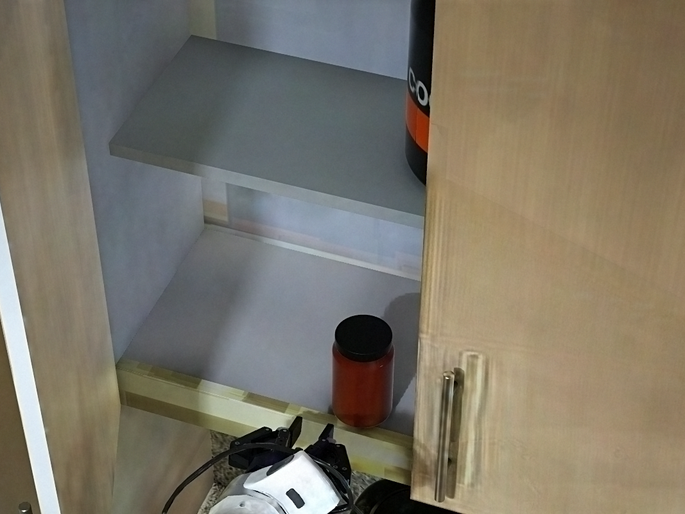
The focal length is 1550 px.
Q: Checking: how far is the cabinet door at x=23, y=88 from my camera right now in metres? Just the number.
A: 1.30
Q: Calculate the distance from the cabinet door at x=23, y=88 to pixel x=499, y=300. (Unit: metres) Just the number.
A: 0.54
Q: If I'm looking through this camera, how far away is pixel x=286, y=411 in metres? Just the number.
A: 1.84
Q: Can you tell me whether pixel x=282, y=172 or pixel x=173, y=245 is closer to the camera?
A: pixel x=282, y=172
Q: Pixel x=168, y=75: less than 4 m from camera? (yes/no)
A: yes
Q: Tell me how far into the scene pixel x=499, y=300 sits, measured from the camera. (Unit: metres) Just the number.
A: 1.57
